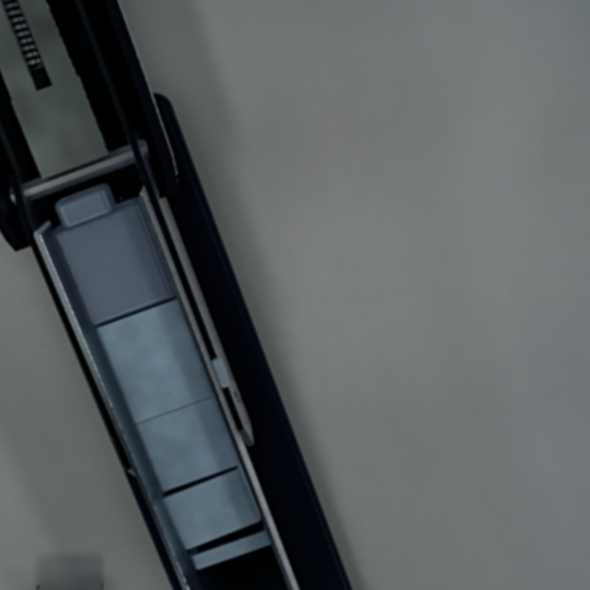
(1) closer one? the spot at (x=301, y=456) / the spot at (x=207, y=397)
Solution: The spot at (x=207, y=397).
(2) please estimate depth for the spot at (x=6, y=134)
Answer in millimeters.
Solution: 112 mm.
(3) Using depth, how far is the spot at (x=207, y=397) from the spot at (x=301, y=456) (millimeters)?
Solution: 33 mm.
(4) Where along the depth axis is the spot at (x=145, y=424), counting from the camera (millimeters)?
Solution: 120 mm.
